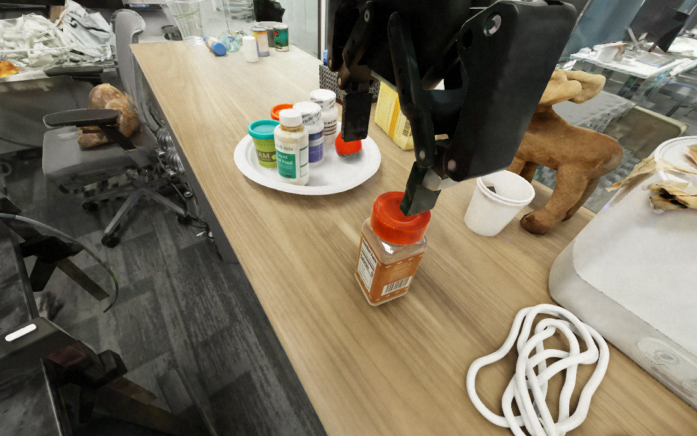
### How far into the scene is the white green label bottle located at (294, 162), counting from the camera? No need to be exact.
0.34 m.

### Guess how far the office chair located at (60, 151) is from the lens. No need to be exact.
1.29 m.

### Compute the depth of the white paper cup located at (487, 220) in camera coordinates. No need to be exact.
0.32 m.

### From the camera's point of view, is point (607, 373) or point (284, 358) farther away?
Point (284, 358).

